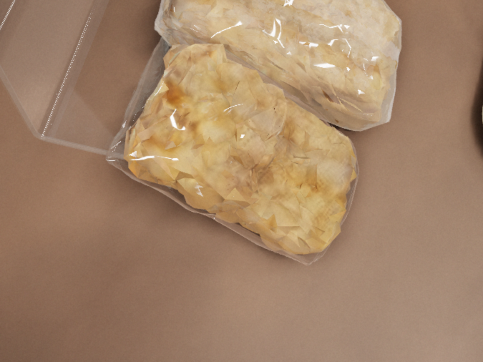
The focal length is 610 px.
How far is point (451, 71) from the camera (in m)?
0.340
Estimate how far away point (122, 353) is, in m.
0.249
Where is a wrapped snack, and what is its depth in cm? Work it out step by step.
Position in the image: (284, 154)
Edges: (133, 91), (351, 201)
Apparent size = √((351 - 133)² + (201 - 91)²) = 244 px
Real size ≈ 10.5 cm
Depth = focal length × real size / apparent size = 610 × 10.5 / 244 = 26.2 cm
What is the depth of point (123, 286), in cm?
26.0
